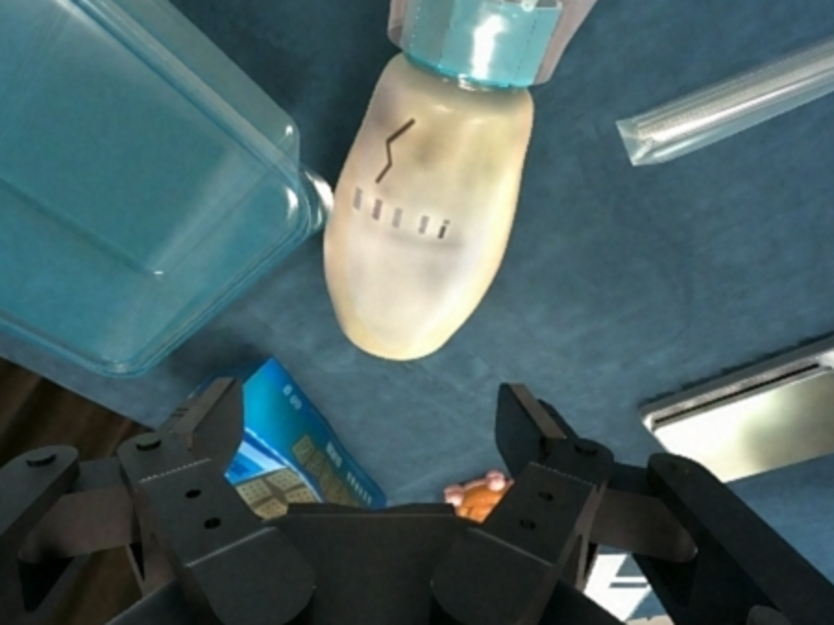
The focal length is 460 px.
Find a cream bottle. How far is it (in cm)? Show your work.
Pixel: (381, 246)
Edge pixels: (336, 188), (508, 239)
Size in the image = √((508 - 336)² + (239 - 188)²) = 179 px
Real size ≈ 6.6 cm
Distance = focal length · real size / size in the image = 460 · 6.6 / 179 = 17.0 cm
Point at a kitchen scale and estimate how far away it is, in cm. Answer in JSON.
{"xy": [736, 411], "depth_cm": 27.3}
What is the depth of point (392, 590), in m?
0.067
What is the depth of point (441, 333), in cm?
19.5
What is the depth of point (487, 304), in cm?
24.3
